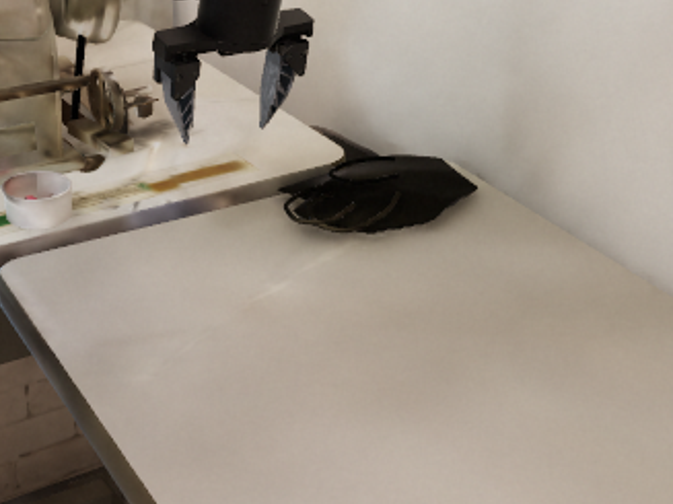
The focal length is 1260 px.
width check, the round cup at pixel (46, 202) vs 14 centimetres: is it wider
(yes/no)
no
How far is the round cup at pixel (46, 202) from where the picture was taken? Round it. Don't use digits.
one hundred ten centimetres
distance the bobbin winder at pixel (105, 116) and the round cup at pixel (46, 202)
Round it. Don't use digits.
twenty centimetres
